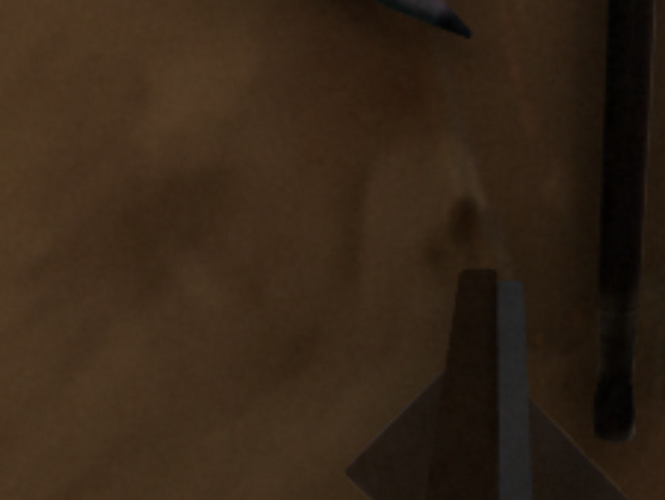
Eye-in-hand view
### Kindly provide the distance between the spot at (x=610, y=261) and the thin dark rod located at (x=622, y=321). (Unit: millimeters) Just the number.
8

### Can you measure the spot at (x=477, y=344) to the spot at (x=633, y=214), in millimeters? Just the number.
31

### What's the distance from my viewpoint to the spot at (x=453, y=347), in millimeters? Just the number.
119

